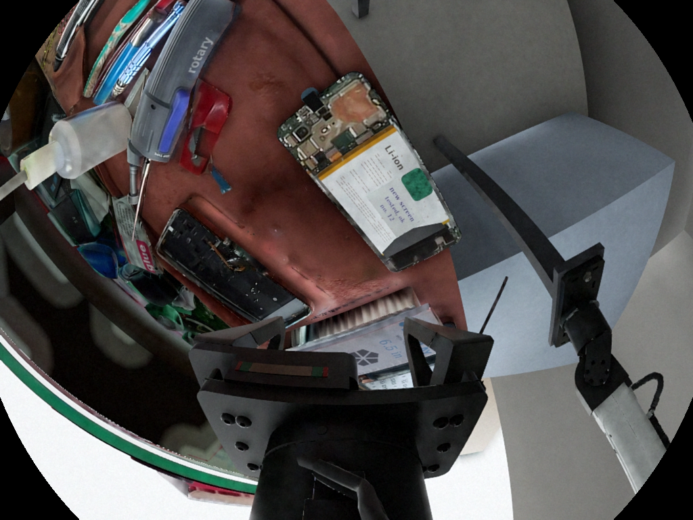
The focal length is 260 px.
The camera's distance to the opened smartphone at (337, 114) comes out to 14.9 cm.
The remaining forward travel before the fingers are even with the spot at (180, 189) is 5.0 cm.
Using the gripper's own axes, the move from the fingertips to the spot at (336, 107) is 0.5 cm left, 14.6 cm up and 1.6 cm forward.
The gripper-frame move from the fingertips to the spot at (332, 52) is 0.7 cm left, 18.4 cm up and 0.6 cm forward.
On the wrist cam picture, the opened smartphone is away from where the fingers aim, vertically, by 14.2 cm up.
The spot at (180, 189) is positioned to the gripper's left.
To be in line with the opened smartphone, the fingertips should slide 0.4 cm left.
